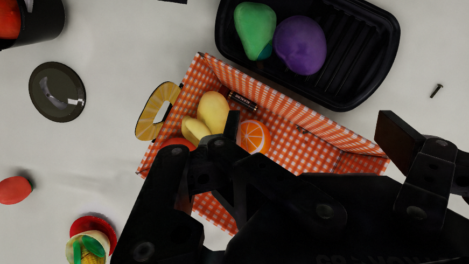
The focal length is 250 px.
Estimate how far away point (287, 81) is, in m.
0.372
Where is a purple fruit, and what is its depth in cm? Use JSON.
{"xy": [296, 33], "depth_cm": 32.0}
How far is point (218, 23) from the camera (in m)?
0.368
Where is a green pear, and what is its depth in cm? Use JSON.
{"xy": [252, 27], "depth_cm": 33.3}
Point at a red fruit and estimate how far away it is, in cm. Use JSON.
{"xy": [21, 188], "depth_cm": 46.9}
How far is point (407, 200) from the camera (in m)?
0.074
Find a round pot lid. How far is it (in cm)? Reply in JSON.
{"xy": [67, 96], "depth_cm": 44.5}
